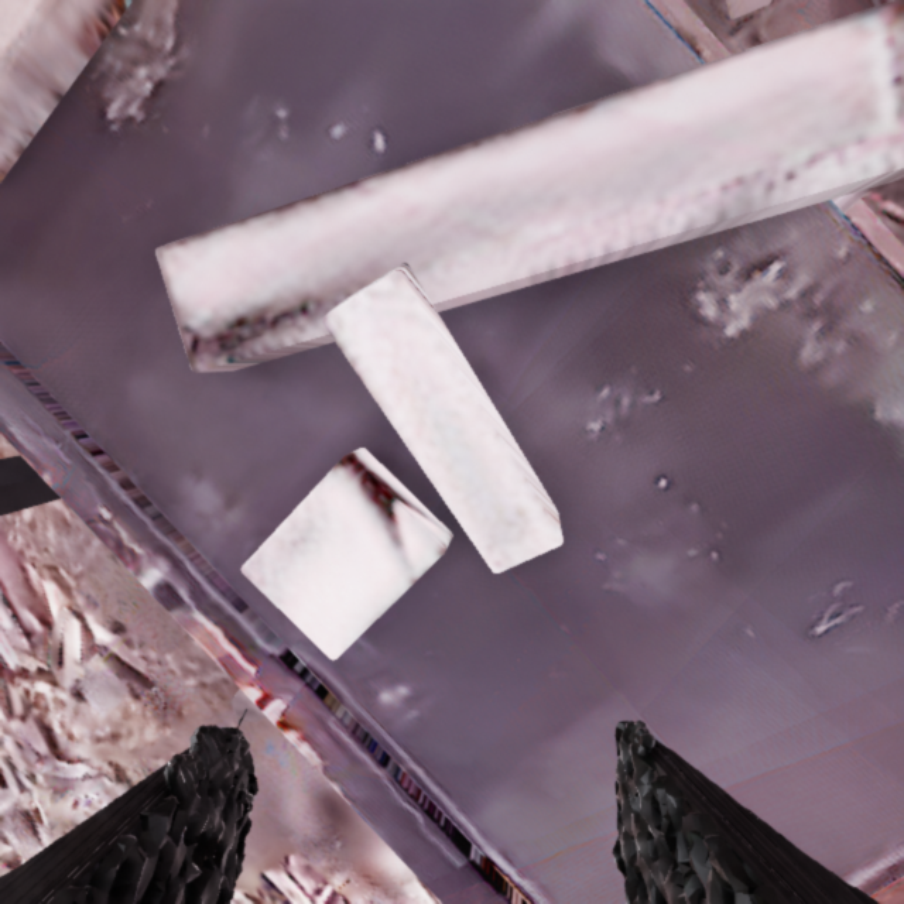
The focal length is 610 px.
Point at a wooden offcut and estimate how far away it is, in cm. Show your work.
Position in the image: (493, 509)
Edge pixels: (362, 288), (528, 560)
Apparent size = sqrt((528 - 362)^2 + (560 - 288)^2) = 319 px
Real size: about 11.4 cm
Depth = focal length * real size / apparent size = 610 * 11.4 / 319 = 21.8 cm
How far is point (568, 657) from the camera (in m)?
0.258
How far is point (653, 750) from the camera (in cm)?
7.8
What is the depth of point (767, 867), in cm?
5.3
